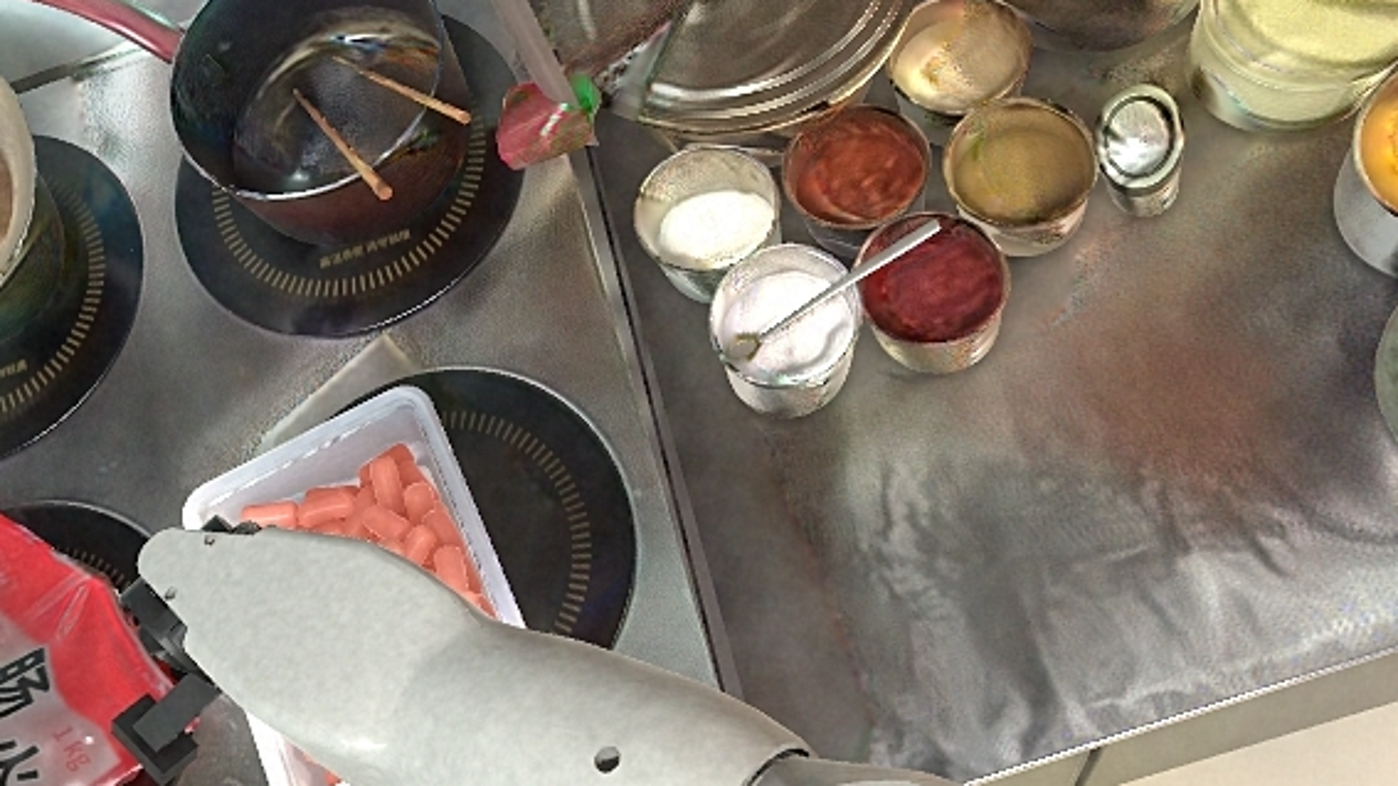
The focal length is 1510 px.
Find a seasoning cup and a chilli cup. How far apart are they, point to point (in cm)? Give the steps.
Seasoning cup: pixel (1026, 193), depth ≈ 118.9 cm
Chilli cup: pixel (844, 161), depth ≈ 122.8 cm
Gap in the image plane ≈ 14.4 cm
Depth gap = 122.8 - 118.9 = 3.9 cm
Straight-line distance = √(gap in the image plane² + depth gap²) = √(14.4² + 3.9²) = 14.9 cm
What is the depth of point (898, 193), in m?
1.205
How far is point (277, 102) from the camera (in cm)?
118.5
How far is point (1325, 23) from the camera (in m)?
1.132
